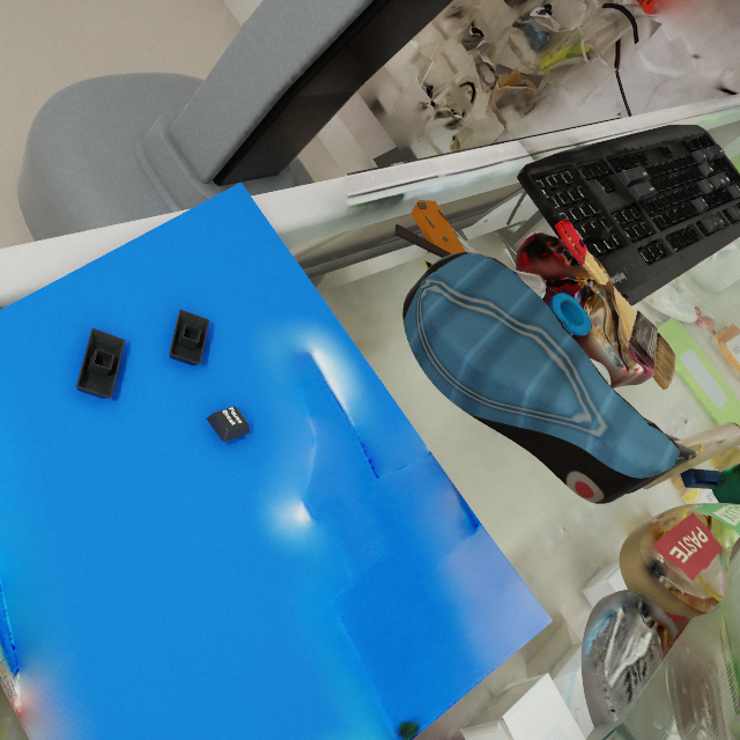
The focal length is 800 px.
The paint brush at 649,338 — depth (inches)? No need to be exact. Answer in a sentence. The scene depth at the paint brush at 649,338 is 28 inches.
The black pause keycap at 232,421 — depth (inches)? No need to be exact. Answer in a sentence. The scene depth at the black pause keycap at 232,421 is 17 inches.
The clear oval container at 629,634 — depth (inches)? No need to be exact. Answer in a sentence. The scene depth at the clear oval container at 629,634 is 20 inches.
The surface at 100,109 — depth (inches)? No need to be exact. Answer in a sentence. The scene depth at the surface at 100,109 is 57 inches.
The surface at 236,275 — depth (inches)? No need to be exact. Answer in a sentence. The scene depth at the surface at 236,275 is 19 inches.
The surface at 249,668 — depth (inches)? No need to be exact. Answer in a sentence. The scene depth at the surface at 249,668 is 15 inches.
From the clear oval container at 629,634, how far is the black pause keycap at 232,421 (inches)? No need to be exact. Answer in a sentence. The clear oval container at 629,634 and the black pause keycap at 232,421 are 11 inches apart.
For this image, determine the depth of the surface at 311,283. Report lengths in inches. No need to be exact. Answer in a sentence. The surface at 311,283 sits 21 inches from the camera.
